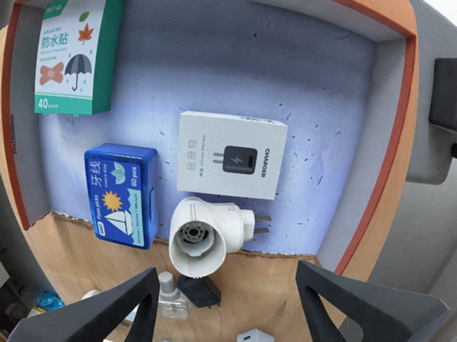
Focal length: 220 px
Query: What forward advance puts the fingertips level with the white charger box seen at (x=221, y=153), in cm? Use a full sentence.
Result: The along-axis distance from the fingertips to the white charger box seen at (x=221, y=153) works out to 5.7 cm.
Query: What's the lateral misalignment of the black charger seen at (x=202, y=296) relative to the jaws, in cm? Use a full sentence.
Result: Measured left/right from the fingertips, the black charger seen at (x=202, y=296) sits 2.4 cm left.
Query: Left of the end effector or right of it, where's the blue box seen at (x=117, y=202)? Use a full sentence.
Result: Relative to my fingers, the blue box seen at (x=117, y=202) is on my left.
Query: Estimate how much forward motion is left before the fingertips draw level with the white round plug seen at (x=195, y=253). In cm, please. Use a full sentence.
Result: For the fingertips to be even with the white round plug seen at (x=195, y=253), the arm must advance 5.0 cm.
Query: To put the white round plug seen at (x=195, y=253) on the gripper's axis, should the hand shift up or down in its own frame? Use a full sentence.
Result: For pointing at the white round plug seen at (x=195, y=253), the required vertical shift in the tool frame is down.
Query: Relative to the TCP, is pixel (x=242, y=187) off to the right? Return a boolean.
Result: True
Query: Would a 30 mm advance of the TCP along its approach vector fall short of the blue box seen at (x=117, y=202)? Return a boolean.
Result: True
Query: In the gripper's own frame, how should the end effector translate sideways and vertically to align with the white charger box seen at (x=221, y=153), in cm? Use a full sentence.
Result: To center the white charger box seen at (x=221, y=153) on the tool axis, the gripper moves 0.2 cm left and 5.4 cm up.
